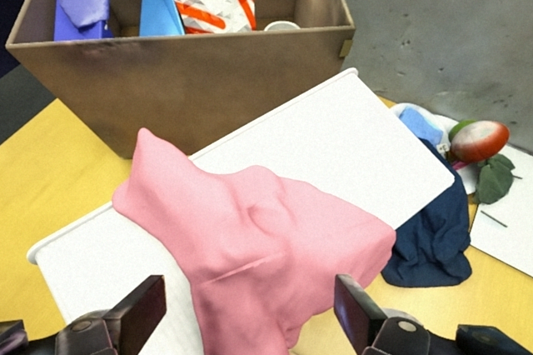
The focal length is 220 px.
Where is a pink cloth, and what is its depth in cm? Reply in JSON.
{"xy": [270, 259], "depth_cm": 14.1}
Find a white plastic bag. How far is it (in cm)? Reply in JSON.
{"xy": [214, 7], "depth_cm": 38.8}
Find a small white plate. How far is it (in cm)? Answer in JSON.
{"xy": [397, 107], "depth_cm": 55.1}
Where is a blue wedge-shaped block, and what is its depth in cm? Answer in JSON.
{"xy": [154, 9], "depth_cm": 36.9}
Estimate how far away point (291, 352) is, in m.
0.394
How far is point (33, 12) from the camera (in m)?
0.333
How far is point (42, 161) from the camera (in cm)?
54.2
